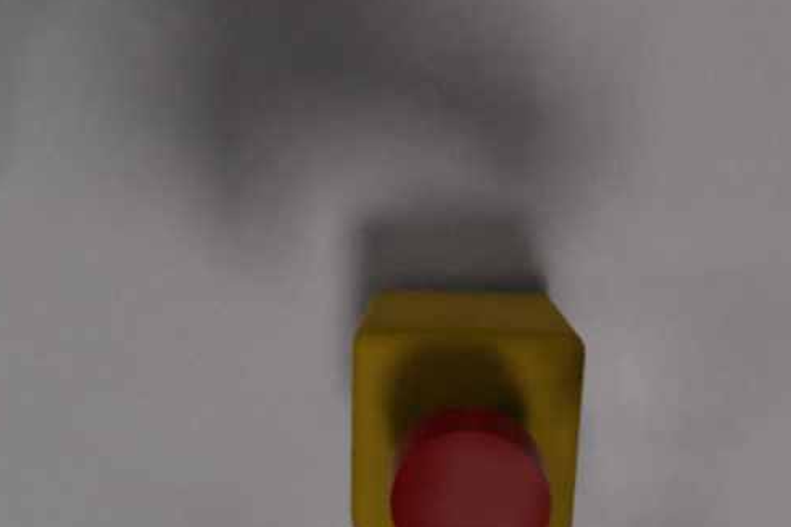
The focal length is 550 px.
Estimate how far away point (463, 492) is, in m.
0.134
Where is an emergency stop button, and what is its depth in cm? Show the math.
Location: (440, 394)
Edges: (351, 430), (578, 438)
Apparent span = sqrt((578 - 351)**2 + (438 - 430)**2) = 227 px
True span ~ 6.8 cm
Distance from the camera = focal length * true span / apparent span = 550 * 6.8 / 227 = 16.5 cm
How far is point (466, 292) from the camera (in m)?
0.206
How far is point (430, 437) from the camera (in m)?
0.135
